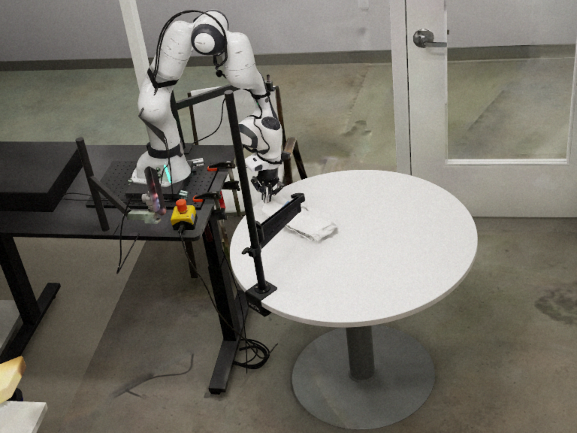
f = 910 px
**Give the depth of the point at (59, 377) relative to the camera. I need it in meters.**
3.90 meters

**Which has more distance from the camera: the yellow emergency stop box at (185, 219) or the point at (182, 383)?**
the point at (182, 383)

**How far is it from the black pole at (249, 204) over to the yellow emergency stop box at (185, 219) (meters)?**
0.37 meters

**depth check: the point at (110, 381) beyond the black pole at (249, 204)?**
yes

